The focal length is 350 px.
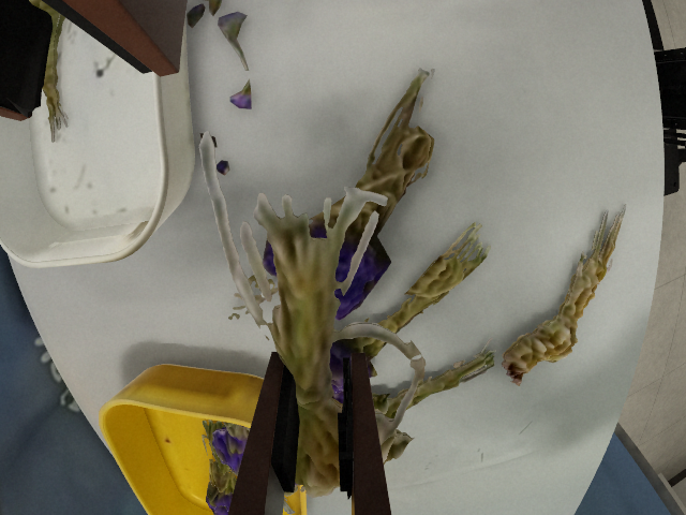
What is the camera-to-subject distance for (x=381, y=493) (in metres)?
0.068

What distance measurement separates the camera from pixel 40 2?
0.129 metres

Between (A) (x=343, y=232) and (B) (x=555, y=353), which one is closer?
(A) (x=343, y=232)

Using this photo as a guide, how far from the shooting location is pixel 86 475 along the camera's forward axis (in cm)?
26.4

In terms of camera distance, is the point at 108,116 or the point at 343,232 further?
the point at 108,116

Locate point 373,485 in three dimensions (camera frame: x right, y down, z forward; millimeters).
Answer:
(7, 53, 70)

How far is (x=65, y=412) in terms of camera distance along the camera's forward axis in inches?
10.63

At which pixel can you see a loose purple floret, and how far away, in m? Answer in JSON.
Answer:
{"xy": [241, 99], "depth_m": 0.183}

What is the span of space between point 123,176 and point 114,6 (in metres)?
0.206

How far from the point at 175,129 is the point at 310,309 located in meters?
0.129

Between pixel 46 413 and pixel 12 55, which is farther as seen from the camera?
pixel 46 413

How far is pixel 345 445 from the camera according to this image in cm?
8.0

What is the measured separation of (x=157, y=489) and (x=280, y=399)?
30.8 centimetres

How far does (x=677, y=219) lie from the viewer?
95.1cm

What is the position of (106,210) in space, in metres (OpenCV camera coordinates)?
(-0.164, -0.032, 0.206)

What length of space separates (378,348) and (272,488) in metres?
0.151

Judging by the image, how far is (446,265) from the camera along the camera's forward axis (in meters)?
0.213

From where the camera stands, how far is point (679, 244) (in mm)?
985
